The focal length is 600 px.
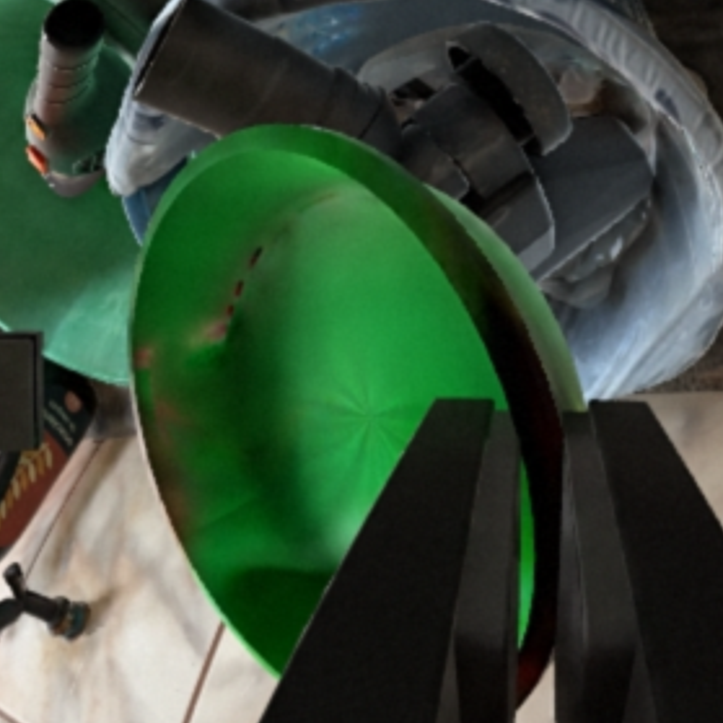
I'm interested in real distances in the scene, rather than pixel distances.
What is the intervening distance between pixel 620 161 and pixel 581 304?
0.306ft

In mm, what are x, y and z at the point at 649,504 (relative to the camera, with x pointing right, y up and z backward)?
(20, -10, -38)

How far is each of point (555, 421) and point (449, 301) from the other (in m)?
0.04

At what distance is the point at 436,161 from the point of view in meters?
0.20

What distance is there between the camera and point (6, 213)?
0.62 metres

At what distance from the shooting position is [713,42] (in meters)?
0.31

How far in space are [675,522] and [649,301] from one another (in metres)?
0.25

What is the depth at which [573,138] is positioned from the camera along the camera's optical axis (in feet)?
0.81

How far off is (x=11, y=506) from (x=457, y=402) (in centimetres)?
63.9

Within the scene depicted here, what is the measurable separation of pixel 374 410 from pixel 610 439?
57 millimetres

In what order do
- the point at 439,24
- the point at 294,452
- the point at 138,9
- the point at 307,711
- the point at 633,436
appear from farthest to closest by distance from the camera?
the point at 138,9 → the point at 439,24 → the point at 294,452 → the point at 633,436 → the point at 307,711

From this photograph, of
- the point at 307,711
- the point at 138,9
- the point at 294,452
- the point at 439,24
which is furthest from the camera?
the point at 138,9

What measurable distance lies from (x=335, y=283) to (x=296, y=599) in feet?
0.20

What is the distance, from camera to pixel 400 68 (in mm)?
277

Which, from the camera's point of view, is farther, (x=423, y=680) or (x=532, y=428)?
(x=532, y=428)

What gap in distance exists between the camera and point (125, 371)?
1.966ft

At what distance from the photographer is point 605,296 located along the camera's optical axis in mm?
300

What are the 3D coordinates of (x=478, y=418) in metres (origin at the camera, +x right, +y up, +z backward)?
(0.011, -0.006, -0.057)

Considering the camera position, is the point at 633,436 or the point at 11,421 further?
the point at 11,421

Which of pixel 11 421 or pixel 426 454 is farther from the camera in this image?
pixel 11 421

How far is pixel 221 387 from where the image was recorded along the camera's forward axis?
130 millimetres

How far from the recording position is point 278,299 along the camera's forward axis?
0.12 m

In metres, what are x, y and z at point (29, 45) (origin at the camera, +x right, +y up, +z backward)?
(-0.371, 0.353, -0.528)
